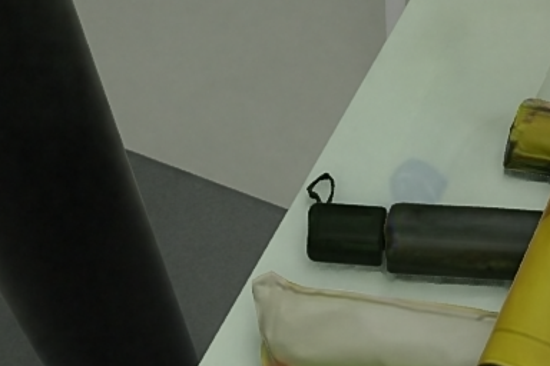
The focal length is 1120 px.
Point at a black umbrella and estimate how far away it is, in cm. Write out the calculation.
Pixel: (434, 232)
Edges: (412, 275), (424, 203)
Size in pixels = sqrt((424 - 412)^2 + (275 - 203)^2) = 73 px
Actual size: about 4.3 cm
Depth = focal length * actual size / size in pixels = 1120 * 4.3 / 73 = 66.0 cm
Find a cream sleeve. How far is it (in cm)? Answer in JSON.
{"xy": [426, 350], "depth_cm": 58.8}
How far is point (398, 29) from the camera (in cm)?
78.7
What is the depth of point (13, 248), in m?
0.75
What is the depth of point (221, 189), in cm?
130.1
